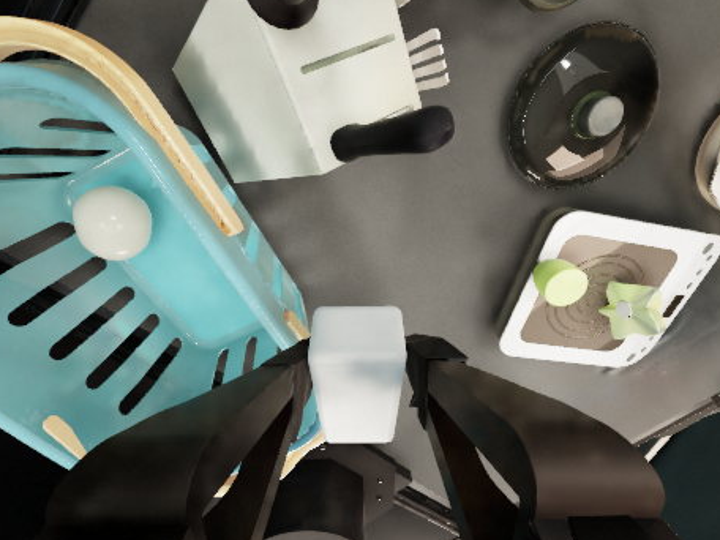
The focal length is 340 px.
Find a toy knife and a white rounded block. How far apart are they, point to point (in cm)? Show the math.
Toy knife: pixel (430, 128), depth ≈ 10.3 cm
White rounded block: pixel (341, 368), depth ≈ 10.2 cm
Gap in the image plane ≈ 7.7 cm
Depth gap = 10.3 - 10.2 = 0.1 cm
Total distance = √(gap in the image plane² + depth gap²) = √(7.7² + 0.1²) = 7.7 cm
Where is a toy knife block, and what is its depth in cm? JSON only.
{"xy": [329, 71], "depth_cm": 13.6}
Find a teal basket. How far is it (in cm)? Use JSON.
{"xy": [196, 280], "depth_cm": 30.8}
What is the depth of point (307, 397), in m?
0.11
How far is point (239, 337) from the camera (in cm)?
33.7
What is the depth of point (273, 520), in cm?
34.0
